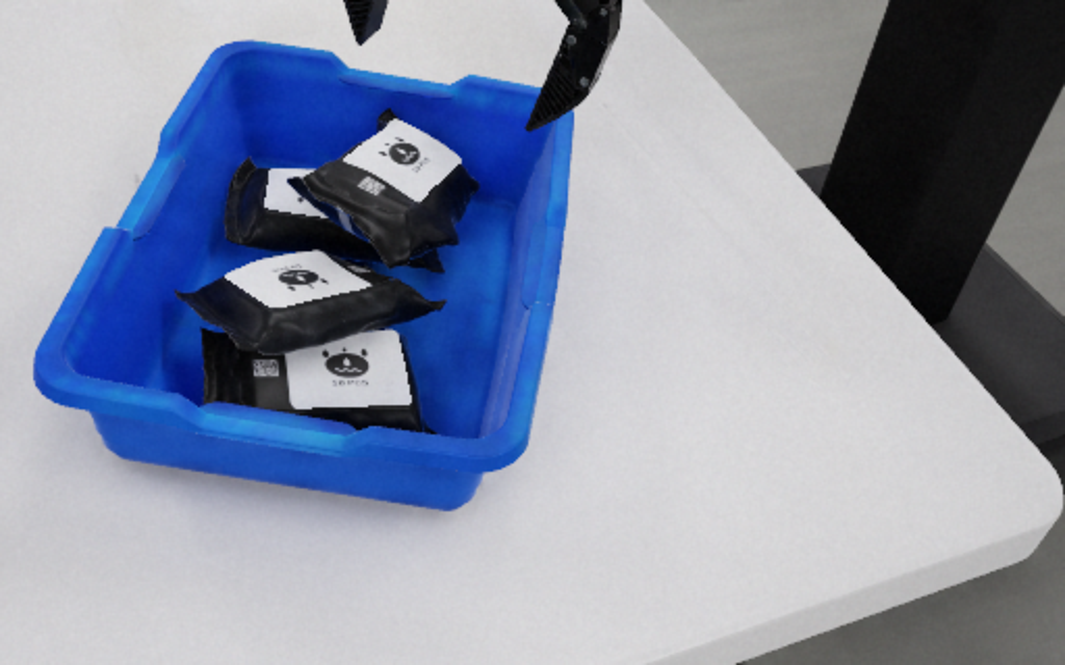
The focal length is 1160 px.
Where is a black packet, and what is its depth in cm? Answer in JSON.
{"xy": [383, 200], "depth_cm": 67.6}
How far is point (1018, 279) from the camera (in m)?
1.604
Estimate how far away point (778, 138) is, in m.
2.288
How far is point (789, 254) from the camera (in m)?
0.800
